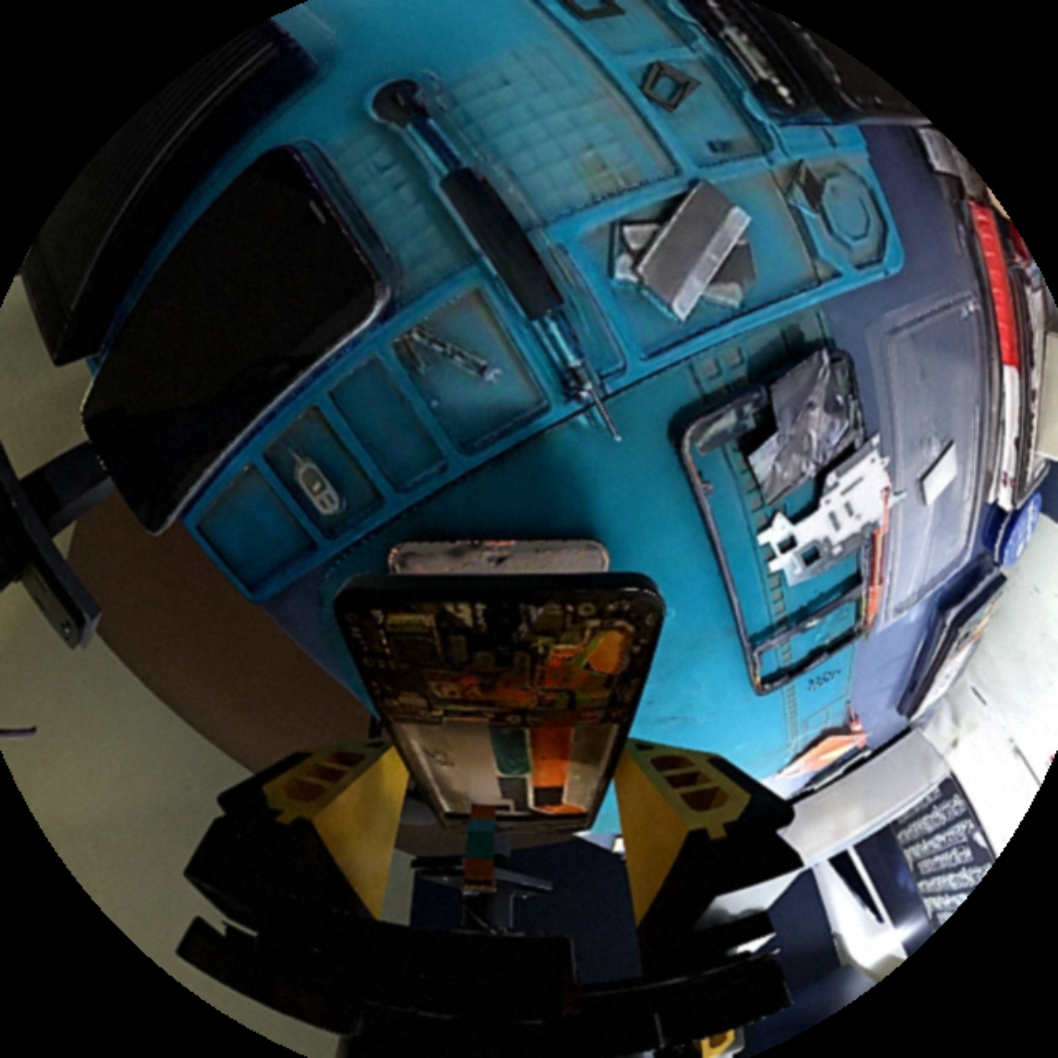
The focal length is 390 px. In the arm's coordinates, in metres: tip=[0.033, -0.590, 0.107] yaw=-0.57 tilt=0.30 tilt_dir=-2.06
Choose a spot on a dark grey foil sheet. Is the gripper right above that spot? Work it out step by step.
Dark grey foil sheet: pixel (784, 462)
Where the gripper would land: (511, 674)
Gap right in the image ≈ 0.089 m
Gap up in the image ≈ 0.091 m
Image right, in the arm's axes = (cos(yaw), sin(yaw)) = (cos(-0.57), sin(-0.57)) = (0.842, -0.540)
Image up, in the arm's axes = (-sin(yaw), cos(yaw)) = (0.540, 0.842)
Move = gap right × image right + gap up × image up = 0.089 × (0.842, -0.540) + 0.091 × (0.540, 0.842) = (0.124, 0.029) m
Goal = tip + move = (0.033, -0.590) + (0.124, 0.029) = (0.157, -0.561) m
Distance to move = √(0.124² + 0.029²) = 0.127 m
Lined up (within 0.02 m)? 0.127 ≥ 0.02, so no
